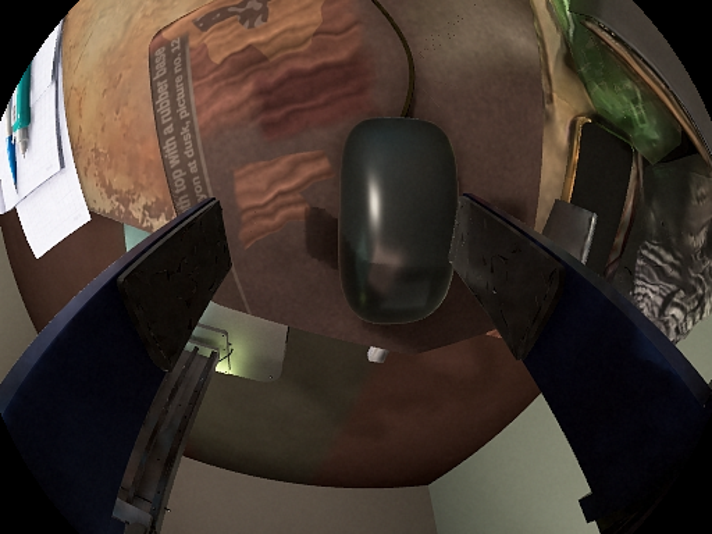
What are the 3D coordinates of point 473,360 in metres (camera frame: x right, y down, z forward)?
(0.657, 0.525, 1.319)

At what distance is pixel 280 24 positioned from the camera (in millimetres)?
85

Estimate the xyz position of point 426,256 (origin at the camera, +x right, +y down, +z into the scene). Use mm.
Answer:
(29, -4, 108)

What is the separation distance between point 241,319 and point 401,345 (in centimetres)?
60.6

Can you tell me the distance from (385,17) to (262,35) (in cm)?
6.0

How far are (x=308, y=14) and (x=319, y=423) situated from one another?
6.182ft

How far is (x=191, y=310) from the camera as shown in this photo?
0.059 metres

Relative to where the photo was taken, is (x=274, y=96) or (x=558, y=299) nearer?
(x=558, y=299)

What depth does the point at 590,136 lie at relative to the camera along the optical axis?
104 mm

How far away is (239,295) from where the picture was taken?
0.154 m

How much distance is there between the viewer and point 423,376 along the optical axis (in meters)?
1.346

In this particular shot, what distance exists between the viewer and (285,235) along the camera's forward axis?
137 millimetres

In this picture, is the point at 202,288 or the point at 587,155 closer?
the point at 202,288

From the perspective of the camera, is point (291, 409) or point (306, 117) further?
point (291, 409)

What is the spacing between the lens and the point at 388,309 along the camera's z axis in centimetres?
12.3

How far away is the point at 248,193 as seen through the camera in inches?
4.94

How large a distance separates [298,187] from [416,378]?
1.440 meters

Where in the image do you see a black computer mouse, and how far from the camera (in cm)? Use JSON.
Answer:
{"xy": [394, 271], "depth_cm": 11.1}
